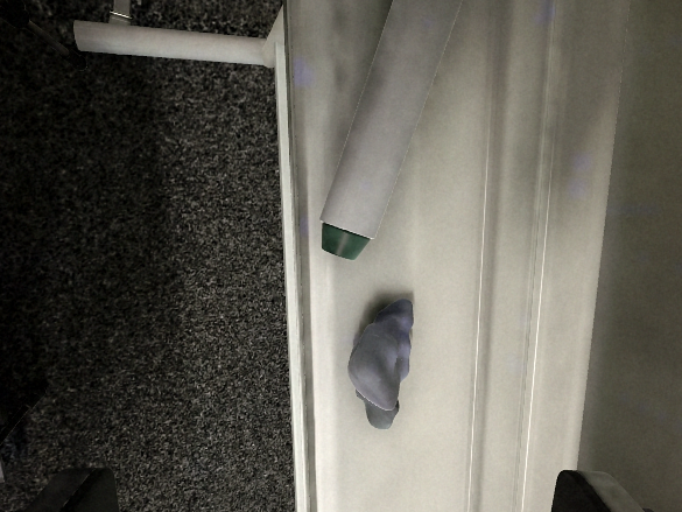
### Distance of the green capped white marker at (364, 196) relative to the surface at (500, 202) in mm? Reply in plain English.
distance from the surface at (500, 202) to the green capped white marker at (364, 196) is roughly 57 mm

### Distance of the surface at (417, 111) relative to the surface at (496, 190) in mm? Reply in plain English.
distance from the surface at (496, 190) to the surface at (417, 111) is roughly 48 mm

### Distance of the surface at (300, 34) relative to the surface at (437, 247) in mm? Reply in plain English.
distance from the surface at (437, 247) to the surface at (300, 34) is roughly 82 mm

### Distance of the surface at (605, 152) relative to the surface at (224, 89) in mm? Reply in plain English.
distance from the surface at (224, 89) to the surface at (605, 152) is roughly 705 mm

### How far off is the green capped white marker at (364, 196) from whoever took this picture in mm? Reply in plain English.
The green capped white marker at (364, 196) appears at a camera distance of 114 mm.

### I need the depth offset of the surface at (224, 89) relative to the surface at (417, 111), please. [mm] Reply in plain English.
Along the optical axis, the surface at (224, 89) is offset behind the surface at (417, 111) by 599 mm.

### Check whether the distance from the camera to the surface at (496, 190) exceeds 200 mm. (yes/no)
No.

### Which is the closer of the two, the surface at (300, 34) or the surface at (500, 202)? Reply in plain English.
Of the surface at (300, 34) and the surface at (500, 202), nearest the camera position is the surface at (300, 34).

